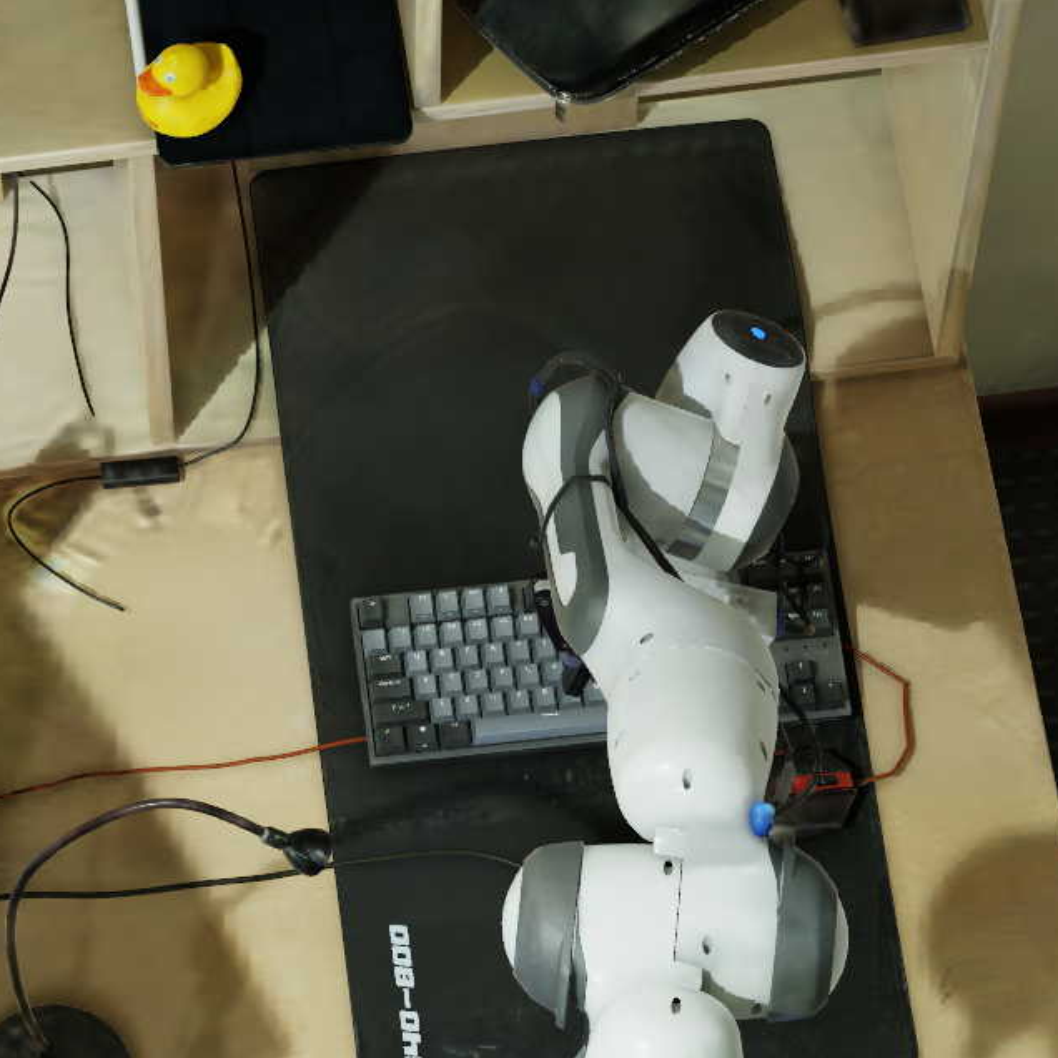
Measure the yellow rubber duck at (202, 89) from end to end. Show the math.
Physical span: about 7.1 cm
Edges: (136, 89), (241, 89)
Apparent span = 241 - 136 = 105 px
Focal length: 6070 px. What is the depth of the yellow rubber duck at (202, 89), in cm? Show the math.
Distance = focal length * physical span / apparent span = 6070 * 7.1 / 105 = 410.4 cm
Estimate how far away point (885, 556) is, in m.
4.553
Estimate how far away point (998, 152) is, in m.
4.929
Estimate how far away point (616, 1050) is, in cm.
380.9
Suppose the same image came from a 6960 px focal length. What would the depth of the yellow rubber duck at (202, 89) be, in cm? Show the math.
Distance = focal length * physical span / apparent span = 6960 * 7.1 / 105 = 470.6 cm
